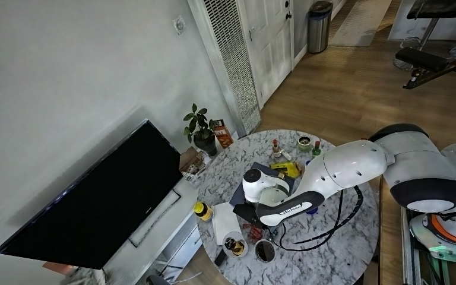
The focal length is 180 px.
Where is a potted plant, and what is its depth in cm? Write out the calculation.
Pixel: (208, 142)
Edge pixels: (184, 131), (215, 128)
Apparent size = √((215 − 184)² + (131 − 128)²) = 31 px
Actual size ≈ 24.0 cm
Depth = focal length × actual size / apparent size = 180 × 24.0 / 31 = 139.4 cm
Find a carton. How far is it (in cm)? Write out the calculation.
Pixel: (199, 163)
Edge pixels: (184, 175), (205, 153)
Apparent size = √((205 − 184)² + (175 − 153)²) = 30 px
Actual size ≈ 24.6 cm
Depth = focal length × actual size / apparent size = 180 × 24.6 / 30 = 147.6 cm
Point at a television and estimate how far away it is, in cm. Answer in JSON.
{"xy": [100, 193], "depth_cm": 109.8}
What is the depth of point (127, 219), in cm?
128.1
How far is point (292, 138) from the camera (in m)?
1.330
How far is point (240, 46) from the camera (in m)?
1.726
